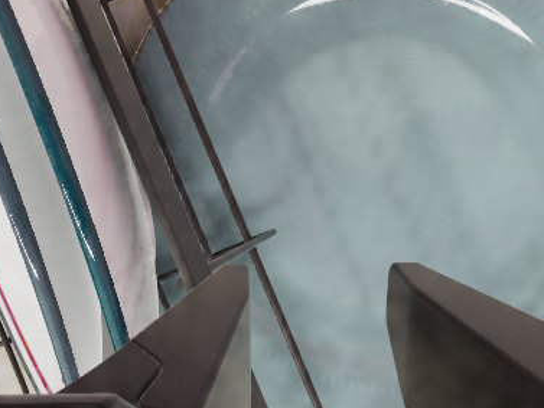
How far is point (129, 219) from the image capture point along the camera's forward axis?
0.512 feet

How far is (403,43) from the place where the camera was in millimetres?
280

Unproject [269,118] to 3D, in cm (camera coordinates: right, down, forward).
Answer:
(-0.1, -3.6, 29.4)

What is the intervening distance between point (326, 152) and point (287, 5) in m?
0.062

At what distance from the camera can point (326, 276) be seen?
29.4cm

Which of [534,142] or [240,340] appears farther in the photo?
[534,142]

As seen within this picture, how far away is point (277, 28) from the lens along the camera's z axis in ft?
0.939

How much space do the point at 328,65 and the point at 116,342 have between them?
0.173m

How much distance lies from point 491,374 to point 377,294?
0.721ft

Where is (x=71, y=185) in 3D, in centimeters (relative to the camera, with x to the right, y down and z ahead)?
(-3.8, -0.4, 13.2)

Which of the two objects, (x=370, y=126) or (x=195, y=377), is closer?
(x=195, y=377)

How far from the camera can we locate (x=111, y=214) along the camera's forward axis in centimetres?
14.6

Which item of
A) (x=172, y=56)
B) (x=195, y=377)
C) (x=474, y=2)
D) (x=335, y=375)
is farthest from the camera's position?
(x=335, y=375)

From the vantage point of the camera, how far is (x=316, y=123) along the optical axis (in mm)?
290

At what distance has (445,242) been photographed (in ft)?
0.928

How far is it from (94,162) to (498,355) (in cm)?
9.6

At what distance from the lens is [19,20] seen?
130mm
